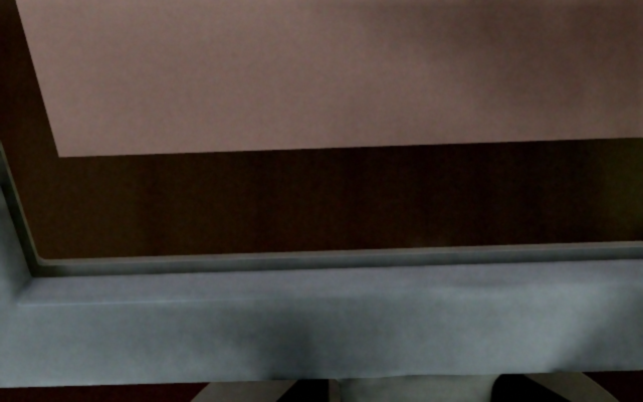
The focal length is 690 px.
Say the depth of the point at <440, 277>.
The depth of the point at <440, 277> is 79 mm.
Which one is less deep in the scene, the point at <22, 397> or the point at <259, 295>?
The nearer to the camera, of the point at <22, 397> and the point at <259, 295>, is the point at <259, 295>.
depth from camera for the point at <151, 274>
The point at <151, 274> lies at roughly 81 mm from the camera.
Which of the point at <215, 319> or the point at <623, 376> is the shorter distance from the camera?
Out of the point at <215, 319> and the point at <623, 376>, closest to the camera is the point at <215, 319>.
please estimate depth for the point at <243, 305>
Seen from the camera, the point at <243, 305> lies at a depth of 80 mm.
